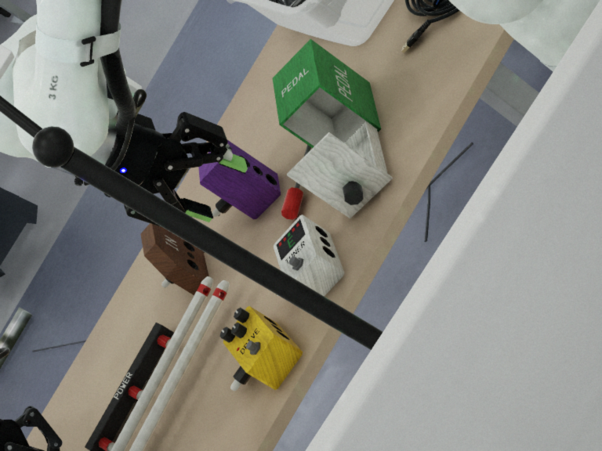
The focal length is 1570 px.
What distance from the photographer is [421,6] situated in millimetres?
2003

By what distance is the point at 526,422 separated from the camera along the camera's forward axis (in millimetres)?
1022

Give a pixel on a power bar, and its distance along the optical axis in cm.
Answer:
(136,376), 204.6 cm

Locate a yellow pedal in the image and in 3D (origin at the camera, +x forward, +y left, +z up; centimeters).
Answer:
(246, 340), at (180.9, 6.3, -13.2)

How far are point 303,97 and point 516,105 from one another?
39.1 centimetres

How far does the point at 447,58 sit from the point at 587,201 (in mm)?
890

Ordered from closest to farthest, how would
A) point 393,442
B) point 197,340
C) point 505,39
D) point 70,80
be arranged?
1. point 393,442
2. point 70,80
3. point 505,39
4. point 197,340

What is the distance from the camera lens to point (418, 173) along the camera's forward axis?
179.3 cm

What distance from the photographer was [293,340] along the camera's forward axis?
181.7 centimetres

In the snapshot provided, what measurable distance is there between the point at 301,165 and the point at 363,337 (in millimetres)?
495

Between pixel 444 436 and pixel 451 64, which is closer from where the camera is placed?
pixel 444 436

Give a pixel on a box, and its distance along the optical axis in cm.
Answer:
(347, 174), 181.8 cm

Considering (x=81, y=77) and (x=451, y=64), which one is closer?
(x=81, y=77)

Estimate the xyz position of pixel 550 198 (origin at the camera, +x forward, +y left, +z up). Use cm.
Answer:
(99.8, -15.8, 1.7)

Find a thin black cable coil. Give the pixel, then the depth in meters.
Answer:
(449, 9), 1.924 meters

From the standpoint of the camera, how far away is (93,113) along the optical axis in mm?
1583

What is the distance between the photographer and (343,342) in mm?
3448

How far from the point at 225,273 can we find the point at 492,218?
108.5cm

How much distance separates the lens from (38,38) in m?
1.530

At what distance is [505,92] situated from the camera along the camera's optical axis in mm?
2136

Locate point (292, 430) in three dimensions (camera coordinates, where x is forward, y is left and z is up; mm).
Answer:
(3429, 18, -446)
